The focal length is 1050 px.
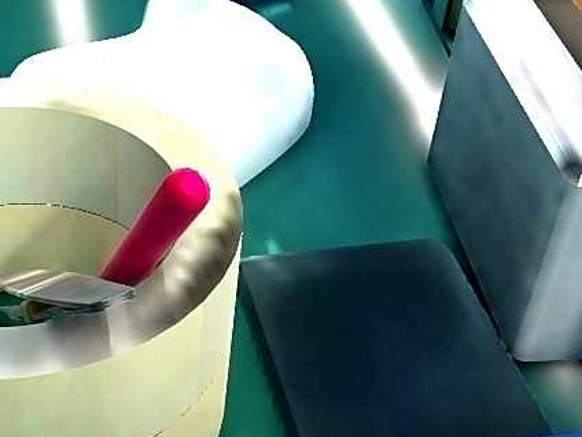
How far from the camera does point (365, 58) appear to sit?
0.403 meters

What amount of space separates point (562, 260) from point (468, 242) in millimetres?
55

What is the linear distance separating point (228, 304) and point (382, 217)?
0.375 ft

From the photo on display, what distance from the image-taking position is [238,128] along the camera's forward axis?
12.86 inches

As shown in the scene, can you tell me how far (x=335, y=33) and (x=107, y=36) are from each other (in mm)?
89

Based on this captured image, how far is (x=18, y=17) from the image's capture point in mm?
400

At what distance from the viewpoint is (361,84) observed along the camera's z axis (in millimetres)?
388

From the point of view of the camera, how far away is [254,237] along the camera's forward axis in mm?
315

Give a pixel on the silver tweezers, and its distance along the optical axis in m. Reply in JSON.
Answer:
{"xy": [63, 290], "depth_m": 0.198}

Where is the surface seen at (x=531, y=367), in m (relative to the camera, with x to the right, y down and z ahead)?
(0.065, 0.040, 0.286)

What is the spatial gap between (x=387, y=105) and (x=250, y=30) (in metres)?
0.056

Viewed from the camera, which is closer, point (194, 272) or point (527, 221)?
point (194, 272)

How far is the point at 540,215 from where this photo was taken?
263mm

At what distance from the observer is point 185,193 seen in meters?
0.174

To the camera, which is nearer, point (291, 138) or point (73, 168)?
point (73, 168)

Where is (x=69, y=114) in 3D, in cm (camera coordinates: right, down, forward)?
(-5.3, -2.5, 25.1)

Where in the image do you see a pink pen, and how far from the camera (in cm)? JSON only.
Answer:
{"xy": [158, 224], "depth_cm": 18.5}

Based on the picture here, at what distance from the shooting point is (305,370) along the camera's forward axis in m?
0.271

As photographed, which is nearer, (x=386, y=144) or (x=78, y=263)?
(x=78, y=263)
